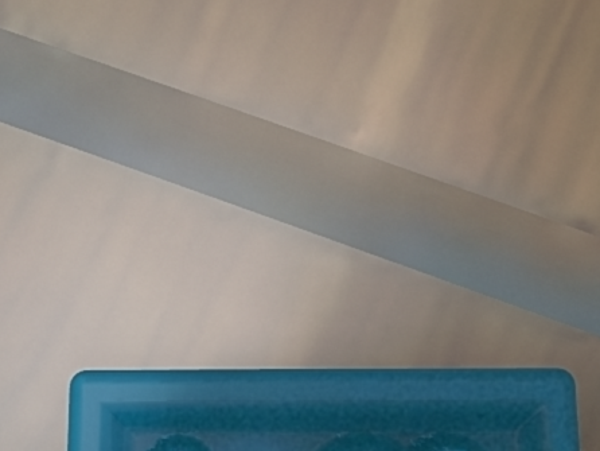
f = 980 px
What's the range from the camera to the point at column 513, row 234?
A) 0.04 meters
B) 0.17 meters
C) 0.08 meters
B

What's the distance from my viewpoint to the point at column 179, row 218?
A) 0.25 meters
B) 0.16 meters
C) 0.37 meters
B

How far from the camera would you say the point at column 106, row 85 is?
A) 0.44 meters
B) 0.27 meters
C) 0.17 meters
C

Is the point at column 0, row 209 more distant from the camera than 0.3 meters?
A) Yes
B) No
B

